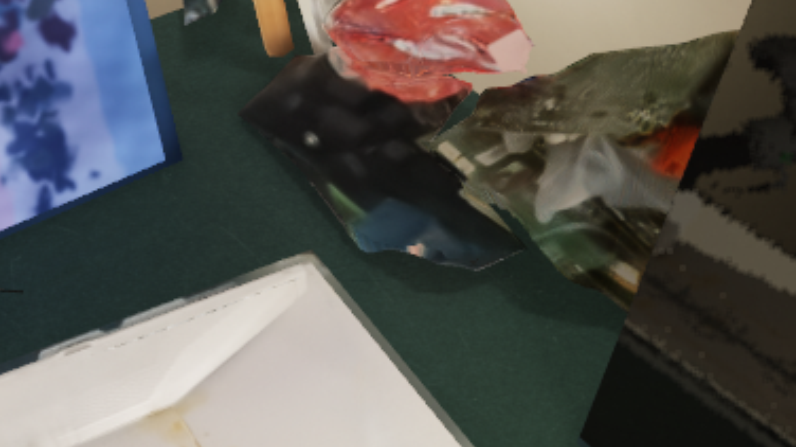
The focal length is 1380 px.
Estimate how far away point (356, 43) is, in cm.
102.6
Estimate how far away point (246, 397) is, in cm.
86.9
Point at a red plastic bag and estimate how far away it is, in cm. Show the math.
Location: (394, 9)
Edge pixels: (326, 16), (516, 16)
Apparent span = 516 - 326 = 190 px
True span ≈ 14.7 cm
Depth = focal length × true span / apparent span = 1380 × 14.7 / 190 = 106.8 cm
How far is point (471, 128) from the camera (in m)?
1.044
